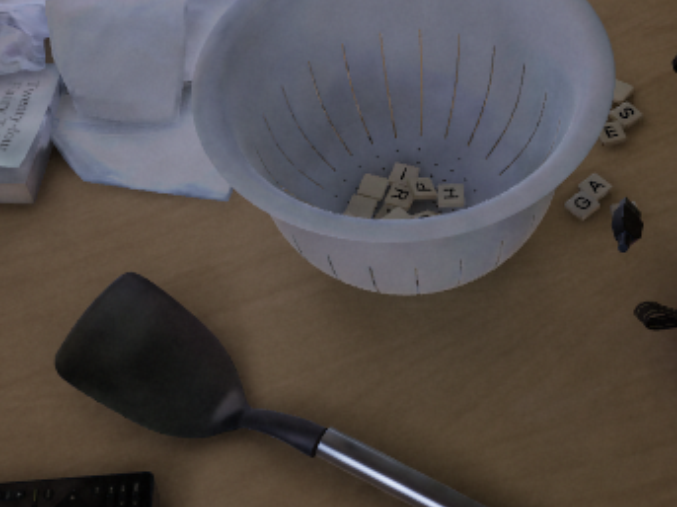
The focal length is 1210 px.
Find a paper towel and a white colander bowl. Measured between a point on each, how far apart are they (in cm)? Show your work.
Paper towel: pixel (125, 73), depth ≈ 97.4 cm
White colander bowl: pixel (273, 34), depth ≈ 82.5 cm
Difference across the image ≈ 13.3 cm
Depth difference = 97.4 - 82.5 = 14.9 cm
Total distance = sqrt(difference across the image^2 + depth difference^2) = sqrt(13.3^2 + 14.9^2) = 20.0 cm
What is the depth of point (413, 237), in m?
0.692
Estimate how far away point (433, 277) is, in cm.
77.4
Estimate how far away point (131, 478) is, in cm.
76.5
